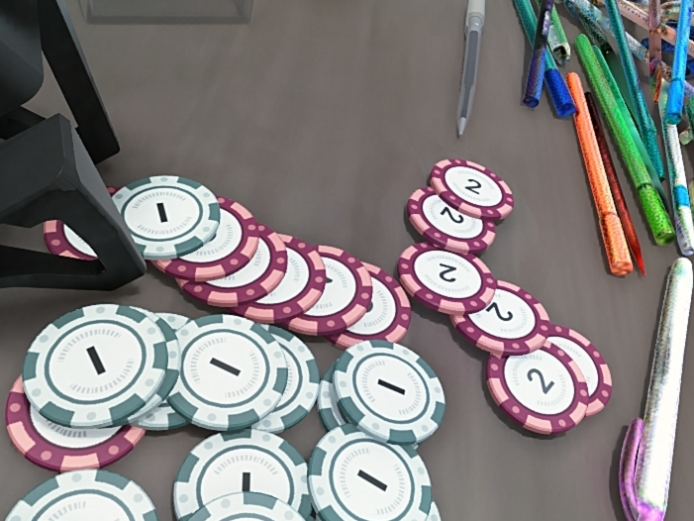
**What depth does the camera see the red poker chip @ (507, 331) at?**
0.28 m.

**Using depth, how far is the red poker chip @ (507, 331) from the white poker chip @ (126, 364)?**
0.13 m.

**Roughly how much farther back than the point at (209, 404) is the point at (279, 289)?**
0.03 m.

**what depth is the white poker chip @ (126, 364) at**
0.23 m.

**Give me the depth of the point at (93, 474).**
0.22 m.

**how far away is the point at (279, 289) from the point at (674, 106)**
0.26 m.

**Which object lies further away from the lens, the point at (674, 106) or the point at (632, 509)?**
The point at (674, 106).

